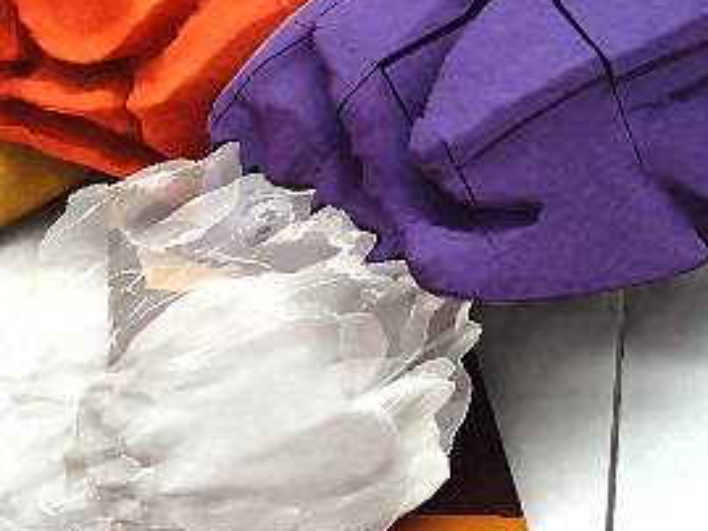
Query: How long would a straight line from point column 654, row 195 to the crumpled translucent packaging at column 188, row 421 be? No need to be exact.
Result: Roughly 16 cm.
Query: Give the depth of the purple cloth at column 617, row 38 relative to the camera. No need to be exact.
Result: Roughly 143 cm.
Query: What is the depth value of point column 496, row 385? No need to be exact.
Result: Roughly 148 cm.
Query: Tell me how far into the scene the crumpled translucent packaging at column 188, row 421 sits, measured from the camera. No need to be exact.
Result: Roughly 139 cm.
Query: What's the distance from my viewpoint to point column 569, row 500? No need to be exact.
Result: Roughly 145 cm.
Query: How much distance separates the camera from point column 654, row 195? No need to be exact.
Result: Roughly 144 cm.
